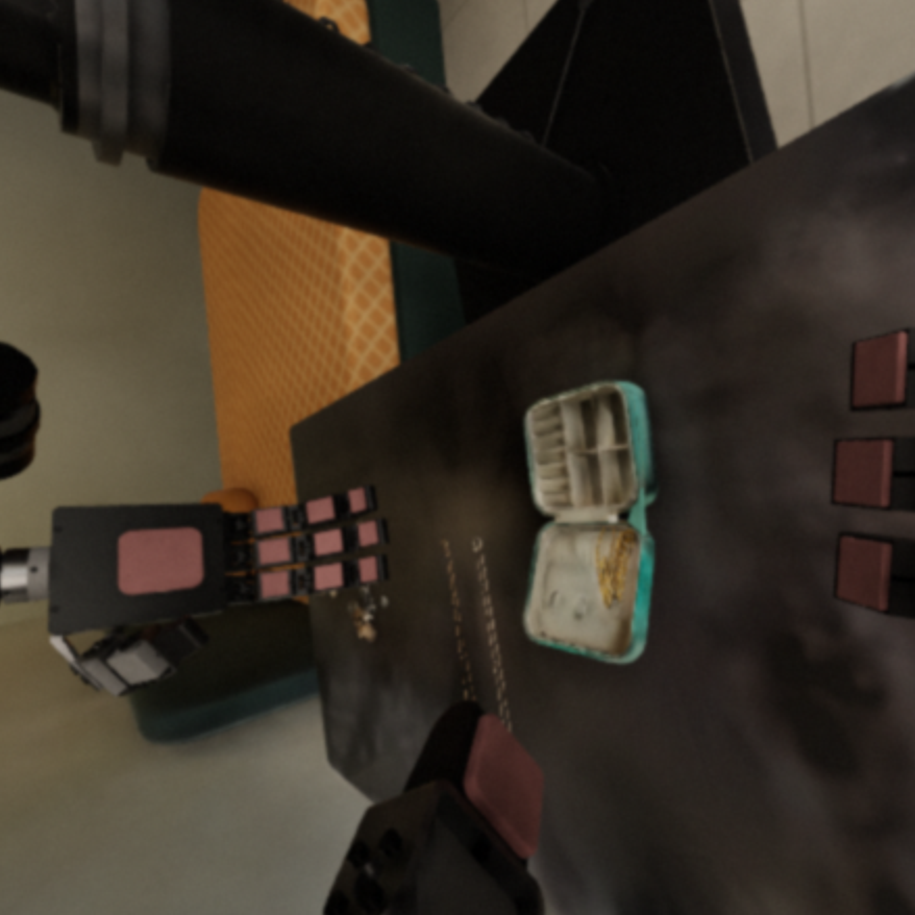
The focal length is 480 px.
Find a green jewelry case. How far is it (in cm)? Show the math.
Pixel: (582, 486)
Opposite edges: (590, 386), (590, 656)
Apparent size = 656 - 386 = 270 px
Actual size ≈ 19.4 cm
Distance from the camera = focal length * actual size / apparent size = 480 * 19.4 / 270 = 34.5 cm
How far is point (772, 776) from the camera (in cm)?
30.2
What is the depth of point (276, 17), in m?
0.40
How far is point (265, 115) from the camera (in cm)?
41.4
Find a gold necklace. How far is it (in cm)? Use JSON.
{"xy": [628, 534], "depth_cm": 33.7}
